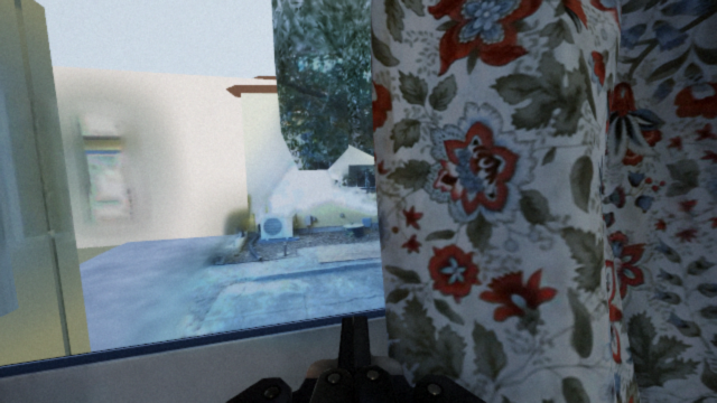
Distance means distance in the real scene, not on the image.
[request] Compute the norm of the vector from pixel (541,148) to pixel (495,155). Use a full sentence.
[reply] The real-world distance between pixel (541,148) and pixel (495,155) is approximately 15 mm.
[request] Which one is less deep in the scene, pixel (541,148) or pixel (673,397)? Use a full sentence.
[reply] Of pixel (673,397) and pixel (541,148), the one nearer the lens is pixel (541,148).
[request] depth from camera for pixel (607,85)
Use a full sentence.
[reply] From the look of it, pixel (607,85) is 109 mm from the camera.
[request] what depth is pixel (523,390) at
Use a full sentence.
[reply] The range from the camera to pixel (523,390) is 94 mm.
[request] What's the distance between pixel (523,390) and pixel (484,106)? Use a full sentence.
[reply] Going straight from pixel (523,390) to pixel (484,106) covers 104 mm.
[request] Using depth, how far is pixel (607,85) from pixel (437,307)? Use a full sentence.
[reply] The real-world distance between pixel (607,85) and pixel (437,307) is approximately 113 mm.
[request] Say the depth of pixel (495,155). Use a full sentence.
[reply] Looking through the camera, pixel (495,155) is about 102 mm away.
[request] What is the distance between the camera and pixel (437,307)? Use a full sentence.
[reply] Pixel (437,307) lies at roughly 106 mm from the camera.
